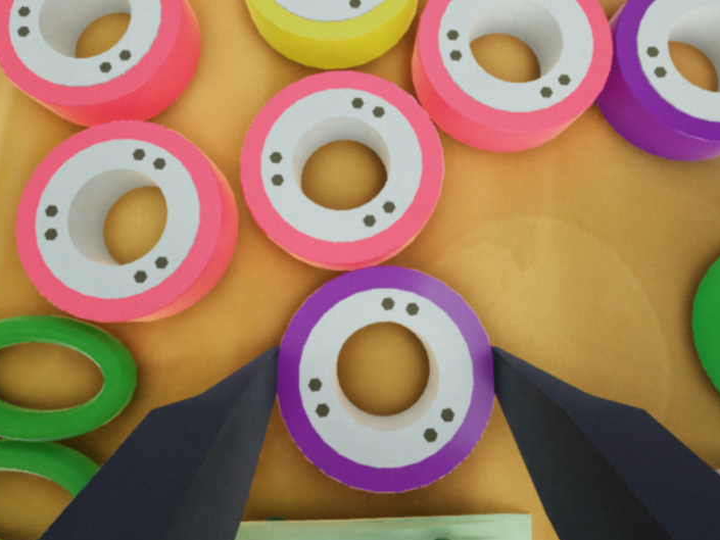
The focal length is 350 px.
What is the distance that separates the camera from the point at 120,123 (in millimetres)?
92

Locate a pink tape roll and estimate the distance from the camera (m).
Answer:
(366,228), 0.087 m

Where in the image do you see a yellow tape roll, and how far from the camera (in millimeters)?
(386,5), 95 millimeters

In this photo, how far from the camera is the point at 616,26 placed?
0.094 metres

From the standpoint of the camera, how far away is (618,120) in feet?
0.322

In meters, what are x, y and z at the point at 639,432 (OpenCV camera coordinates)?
(0.039, 0.023, 0.048)

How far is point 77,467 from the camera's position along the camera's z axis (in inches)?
3.36

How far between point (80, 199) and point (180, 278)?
0.035 meters

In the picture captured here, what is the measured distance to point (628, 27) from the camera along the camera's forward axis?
0.306 ft

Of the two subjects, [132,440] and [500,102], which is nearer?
[132,440]

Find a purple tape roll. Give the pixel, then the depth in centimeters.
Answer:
[433, 438], 8.0 centimeters

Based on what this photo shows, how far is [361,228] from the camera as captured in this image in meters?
0.087

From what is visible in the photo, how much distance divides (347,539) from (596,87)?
0.128m

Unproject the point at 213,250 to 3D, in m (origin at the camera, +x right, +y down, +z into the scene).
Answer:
(-0.036, -0.005, 0.087)

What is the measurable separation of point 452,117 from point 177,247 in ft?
0.259

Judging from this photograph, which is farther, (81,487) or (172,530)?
(81,487)

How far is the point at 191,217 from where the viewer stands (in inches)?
3.46

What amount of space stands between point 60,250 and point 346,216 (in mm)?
71

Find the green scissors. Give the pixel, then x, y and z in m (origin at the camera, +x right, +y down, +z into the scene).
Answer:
(22, 450), at (-0.081, 0.044, 0.085)

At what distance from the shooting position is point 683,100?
9.0cm

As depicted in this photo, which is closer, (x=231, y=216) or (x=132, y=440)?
(x=132, y=440)
